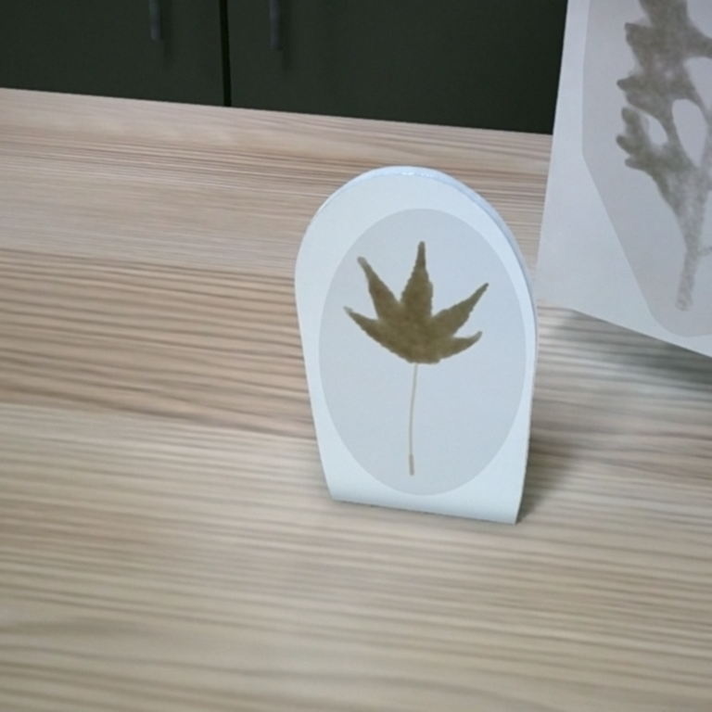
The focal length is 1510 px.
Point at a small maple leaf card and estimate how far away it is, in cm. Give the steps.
Position in the image: (444, 434)
Edges: (299, 328), (537, 352)
Apparent size = √((537 − 299)² + (352 − 328)²) = 239 px
Actual size ≈ 5.7 cm
Depth = focal length × actual size ÷ apparent size = 1510 × 5.7 ÷ 239 = 36.0 cm
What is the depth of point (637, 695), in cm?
33.2
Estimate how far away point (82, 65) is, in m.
1.276
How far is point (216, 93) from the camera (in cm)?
126.4
